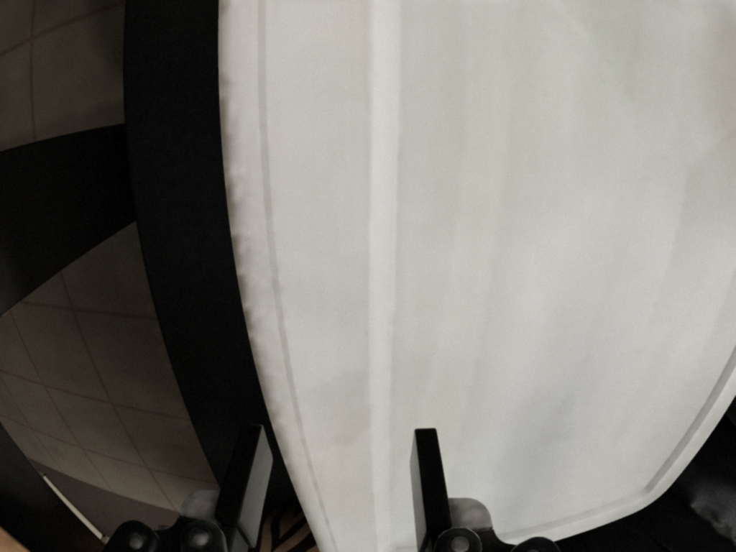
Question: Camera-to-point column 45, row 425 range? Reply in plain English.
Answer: 45.9 inches, roughly.

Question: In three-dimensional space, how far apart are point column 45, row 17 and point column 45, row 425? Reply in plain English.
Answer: About 66.4 inches apart.

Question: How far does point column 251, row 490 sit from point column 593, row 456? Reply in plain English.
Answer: About 11.2 inches, straight-line.

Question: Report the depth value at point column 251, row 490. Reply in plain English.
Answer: Estimated at 3.6 inches.

